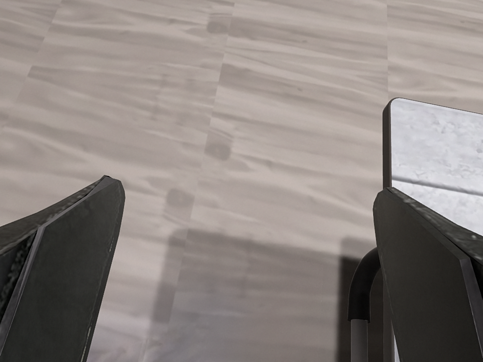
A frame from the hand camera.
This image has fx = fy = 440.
Which way should I jog the tool to line it up with the surface at (386, 313), left or right? right
fingertips to the surface at (459, 170), forward component along the tool axis only (mm)? 146 millimetres
For alignment with the surface at (459, 170), is a left correction of the hand required? Reply YES or NO. NO
In gripper-forward terms, how far away is the surface at (424, 152) from the tips (mm)? 160 millimetres
What's the left-right separation from the fingertips to the surface at (424, 152) (mm)? 151 millimetres right
What's the along-axis gap between the gripper tips and the surface at (386, 313) (mm)? 26 millimetres
